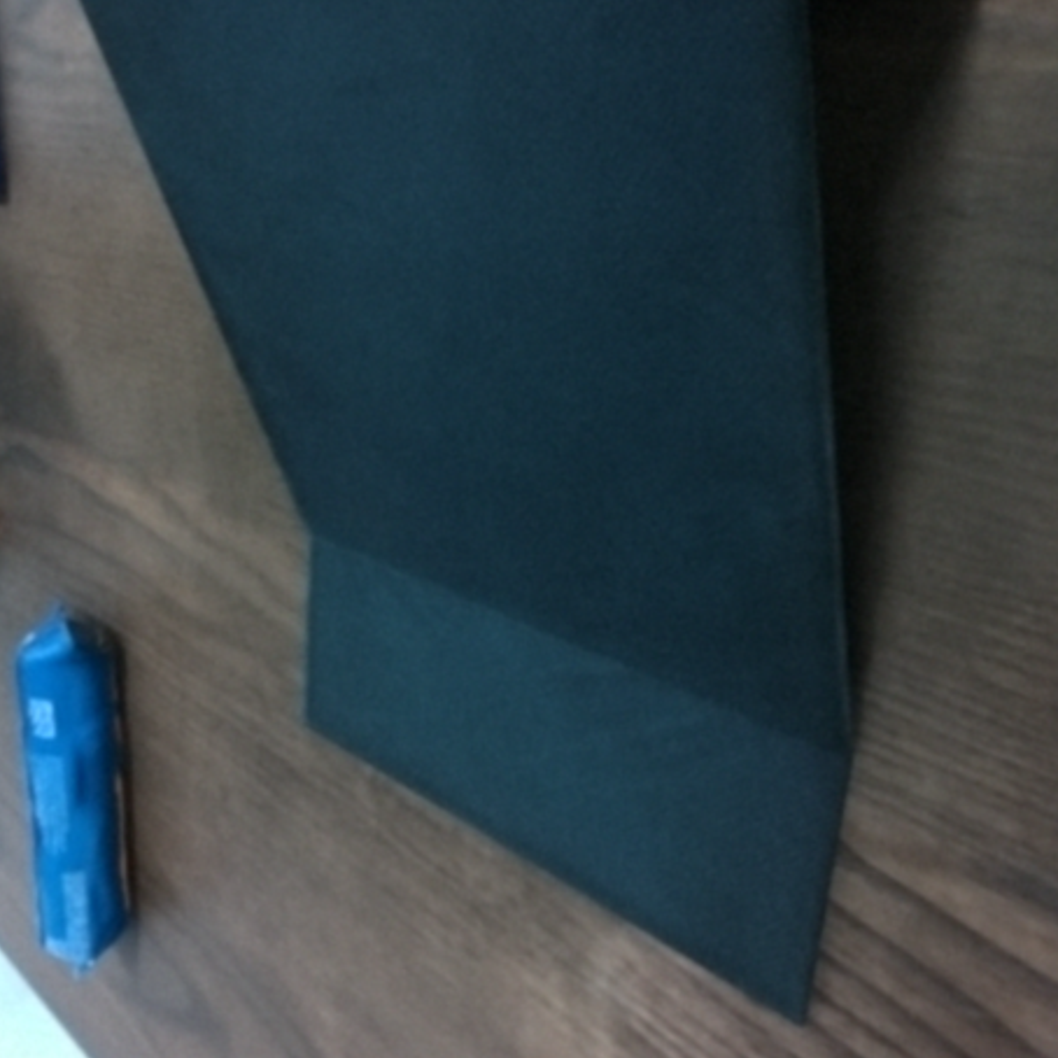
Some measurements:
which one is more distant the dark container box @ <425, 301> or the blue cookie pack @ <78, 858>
the blue cookie pack

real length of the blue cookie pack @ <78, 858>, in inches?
about 6.8 in

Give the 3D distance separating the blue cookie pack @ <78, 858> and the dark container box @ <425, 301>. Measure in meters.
about 0.358 m

